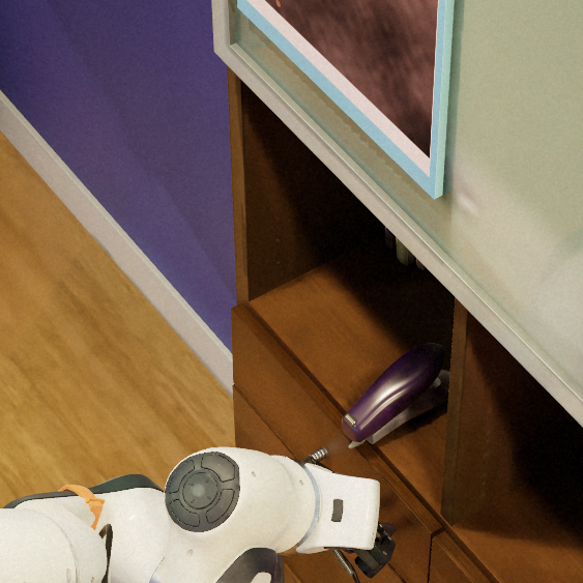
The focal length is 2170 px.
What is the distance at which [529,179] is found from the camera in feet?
5.27

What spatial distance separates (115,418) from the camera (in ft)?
11.59

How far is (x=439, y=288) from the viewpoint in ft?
7.38

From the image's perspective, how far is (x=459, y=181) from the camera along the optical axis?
1701mm

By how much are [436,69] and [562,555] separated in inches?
23.03

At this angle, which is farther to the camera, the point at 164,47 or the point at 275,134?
the point at 164,47

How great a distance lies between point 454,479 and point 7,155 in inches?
82.92

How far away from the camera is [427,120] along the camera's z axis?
1682 millimetres

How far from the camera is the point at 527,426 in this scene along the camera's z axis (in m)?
2.01

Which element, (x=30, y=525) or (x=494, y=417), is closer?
(x=30, y=525)

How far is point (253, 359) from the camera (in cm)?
225.8

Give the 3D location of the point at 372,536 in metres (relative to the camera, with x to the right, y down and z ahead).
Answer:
(0.072, 0.217, 1.918)

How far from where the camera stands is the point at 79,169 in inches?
147.31

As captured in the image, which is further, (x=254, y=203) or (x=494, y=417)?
(x=254, y=203)

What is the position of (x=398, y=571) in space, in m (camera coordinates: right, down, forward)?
(0.107, 0.280, 2.167)

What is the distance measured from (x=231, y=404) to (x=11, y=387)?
14.38 inches

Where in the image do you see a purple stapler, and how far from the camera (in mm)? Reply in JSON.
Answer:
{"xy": [401, 401], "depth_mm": 2091}

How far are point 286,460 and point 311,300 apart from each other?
0.35 meters
